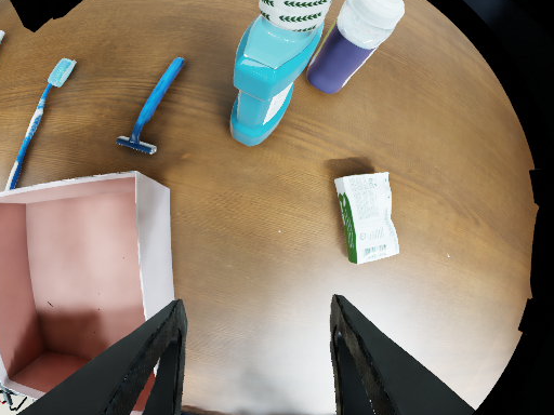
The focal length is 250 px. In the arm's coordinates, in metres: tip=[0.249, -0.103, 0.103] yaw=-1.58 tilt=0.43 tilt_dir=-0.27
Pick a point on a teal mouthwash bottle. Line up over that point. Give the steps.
Teal mouthwash bottle: at (261, 58)
Where the gripper would land: (241, 262)
Gap right in the image ≈ 0.005 m
Gap up in the image ≈ 0.121 m
Image right, in the arm's axes = (cos(yaw), sin(yaw)) = (cos(-1.58), sin(-1.58)) = (-0.009, -1.000)
Image up, in the arm's axes = (-sin(yaw), cos(yaw)) = (1.000, -0.009)
Move = gap right · image right + gap up · image up = 0.005 · (-0.009, -1.000) + 0.121 · (1.000, -0.009) = (0.121, -0.006) m
Target = tip + move = (0.249, -0.103) + (0.121, -0.006) = (0.370, -0.109) m
Distance to move = √(0.121² + (-0.006)²) = 0.121 m
Lined up to begin with (within 0.02 m)? 0.121 ≥ 0.02, so no
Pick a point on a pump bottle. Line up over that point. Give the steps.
Pump bottle: at (333, 65)
Where the gripper would land: (241, 262)
Gap right in the image ≈ 0.083 m
Gap up in the image ≈ 0.184 m
Image right, in the arm's axes = (cos(yaw), sin(yaw)) = (cos(-1.58), sin(-1.58)) = (-0.009, -1.000)
Image up, in the arm's axes = (-sin(yaw), cos(yaw)) = (1.000, -0.009)
Move = gap right · image right + gap up · image up = 0.083 · (-0.009, -1.000) + 0.184 · (1.000, -0.009) = (0.183, -0.085) m
Target = tip + move = (0.249, -0.103) + (0.183, -0.085) = (0.432, -0.188) m
Distance to move = √(0.183² + (-0.085)²) = 0.202 m
Lined up to begin with (within 0.02 m)? 0.202 ≥ 0.02, so no
